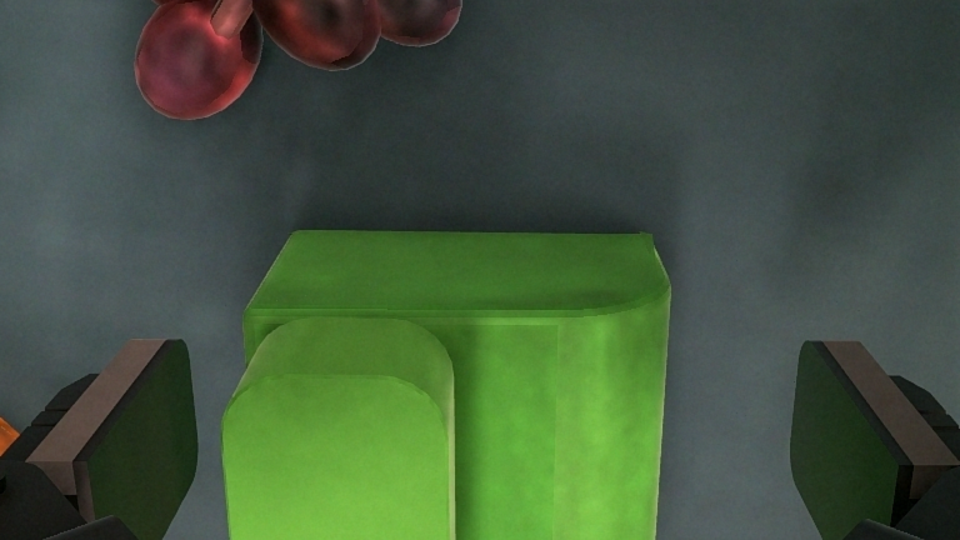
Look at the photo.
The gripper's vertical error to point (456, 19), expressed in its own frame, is 5.0 centimeters up.
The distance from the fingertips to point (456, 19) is 5.5 centimeters.
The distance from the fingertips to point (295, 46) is 5.6 centimeters.
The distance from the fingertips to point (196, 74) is 6.3 centimeters.
